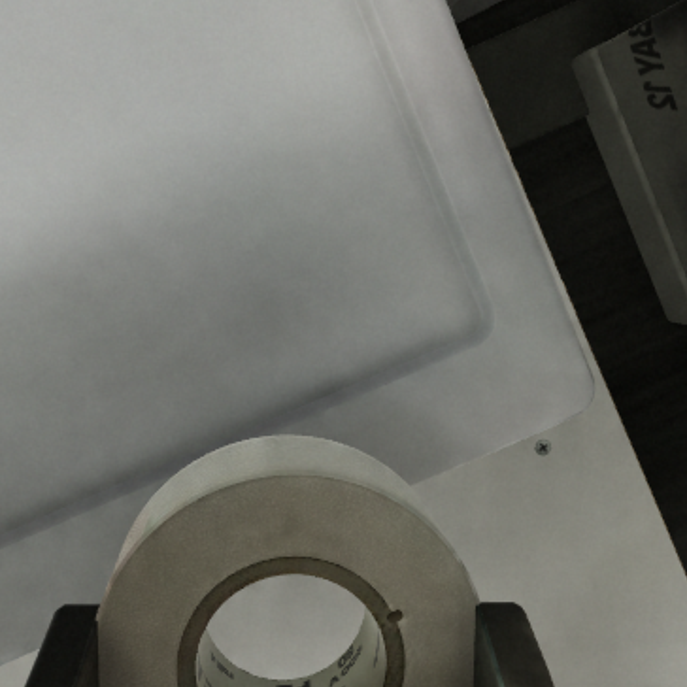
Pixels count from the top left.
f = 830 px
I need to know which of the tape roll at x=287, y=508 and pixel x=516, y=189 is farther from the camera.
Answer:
pixel x=516, y=189
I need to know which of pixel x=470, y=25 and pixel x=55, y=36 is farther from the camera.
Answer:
pixel x=470, y=25
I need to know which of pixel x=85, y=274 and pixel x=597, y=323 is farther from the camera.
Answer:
pixel x=597, y=323
